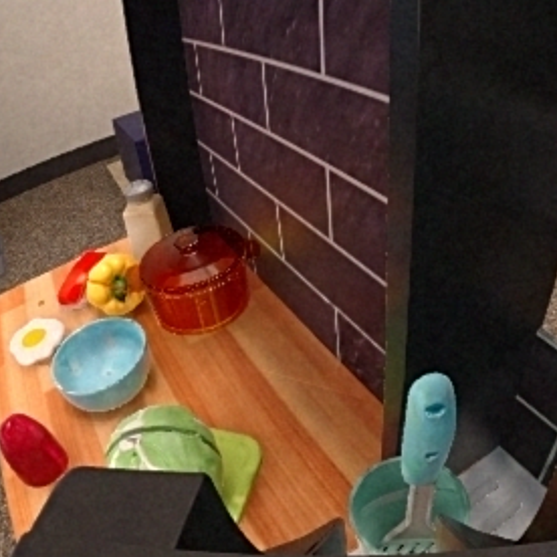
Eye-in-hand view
Input: Quick one: depth of the spatula at (426, 442)? Tell me briefly.
Output: 14.2cm.
Input: If I drew a straight line from the spatula at (426, 442) to the reddish-brown pot at (220, 297), how long would it be? Tell me briefly.
Output: Around 23.8cm.
Input: Guess how far the reddish-brown pot at (220, 297) is from the lens. Tell me briefly.
Output: Its depth is about 36.1cm.
Input: Is the blue bowl at (97, 362) more distant from the camera than 15cm? Return a boolean.
Output: true
Input: Can you tell how far pixel (47, 555) is from the camera? Tell me briefly.
Output: Estimated at 4.1cm.
Input: Which one is less deep in the scene, pixel (360, 136) or pixel (400, 279)? Tell me briefly.
Output: Pixel (400, 279) is closer to the camera.
Input: Tell me how far into the scene pixel (549, 168) sits, measured from the camera. Tell me briefly.
Output: I'd say 14.8cm.
